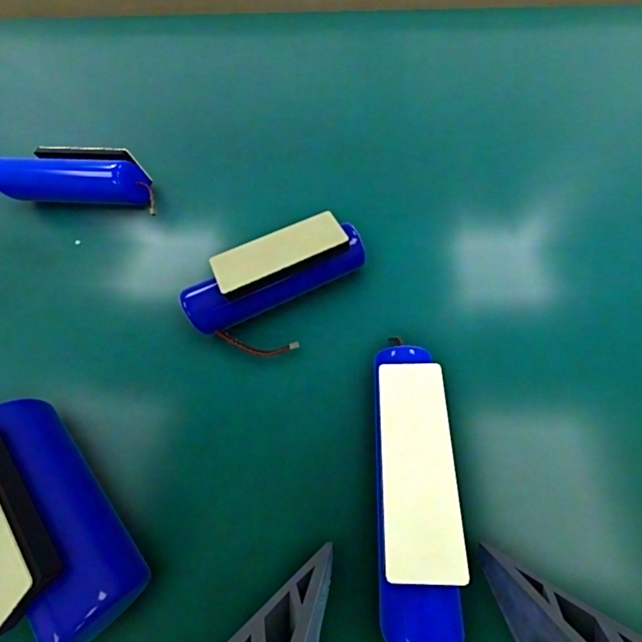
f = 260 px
**Question:** I'd like the distance from the camera to the blue battery seen at (55,502). (Unit: cm) Just the number.
**Answer:** 7.0

**Question:** Distance from camera to point (54,131) minus distance to point (272,495): what is it (cm)? Just the number.
**Answer:** 11.9

**Question:** Q: distance between point (54,131) and the blue battery seen at (55,502) (cm)? Just the number.
**Answer:** 22.1

**Question:** how far apart point (616,314) and point (181,408)
(Unit: cm) Just the number.
**Answer:** 15.9

**Question:** Tell which is farther away: point (490,593) or point (523,288).
**Answer:** point (523,288)

**Question:** Tell me: point (181,408) or point (485,39), which is nearer the camera?
**Answer:** point (181,408)

**Question:** How far does point (616,314) lie from the point of view of this shot (cm)? Just the number.
**Answer:** 7.8

